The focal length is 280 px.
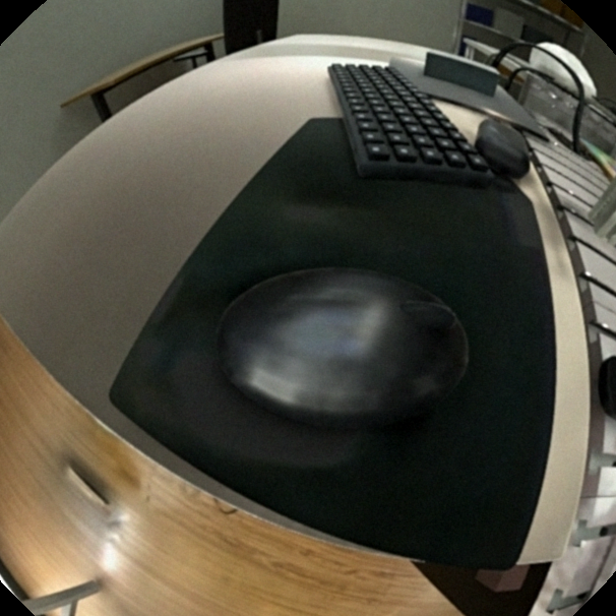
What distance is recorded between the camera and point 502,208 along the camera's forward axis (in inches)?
5.85

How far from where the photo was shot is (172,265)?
13.4 cm

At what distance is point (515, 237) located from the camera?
0.445 feet

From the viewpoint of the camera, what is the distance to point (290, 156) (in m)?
0.177

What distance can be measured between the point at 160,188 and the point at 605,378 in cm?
30.5

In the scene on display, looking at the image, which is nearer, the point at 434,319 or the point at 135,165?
the point at 434,319

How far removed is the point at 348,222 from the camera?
14.0 cm

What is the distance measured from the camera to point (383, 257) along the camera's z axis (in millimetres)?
128

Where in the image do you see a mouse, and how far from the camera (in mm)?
[300,333], 77 mm

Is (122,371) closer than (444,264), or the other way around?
(122,371)

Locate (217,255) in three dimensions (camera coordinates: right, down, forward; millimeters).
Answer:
(-45, -26, 133)

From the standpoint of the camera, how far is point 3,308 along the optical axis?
0.423ft

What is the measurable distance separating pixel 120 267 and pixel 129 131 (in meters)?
0.261

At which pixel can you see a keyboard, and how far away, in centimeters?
[379,104], 18.8 centimeters

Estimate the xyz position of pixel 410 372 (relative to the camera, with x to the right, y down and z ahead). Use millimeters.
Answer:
(29, 18, 75)

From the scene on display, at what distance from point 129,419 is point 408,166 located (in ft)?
0.655

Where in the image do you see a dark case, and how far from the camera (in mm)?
[436,61], 275 mm

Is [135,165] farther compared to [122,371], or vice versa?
[135,165]

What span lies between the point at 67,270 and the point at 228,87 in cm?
33.1

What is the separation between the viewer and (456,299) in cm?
11.6
